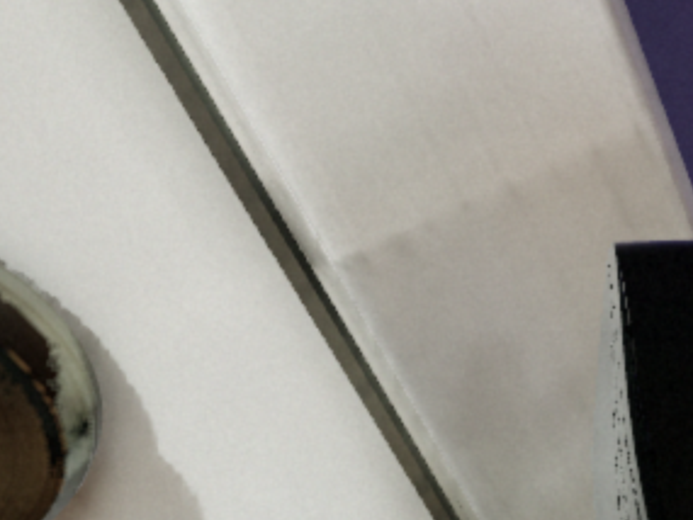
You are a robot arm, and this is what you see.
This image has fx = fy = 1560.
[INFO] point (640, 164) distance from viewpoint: 16.0 cm.
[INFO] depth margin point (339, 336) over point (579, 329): 3.5 cm.
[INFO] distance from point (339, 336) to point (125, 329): 2.8 cm.
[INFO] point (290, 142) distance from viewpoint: 16.0 cm.
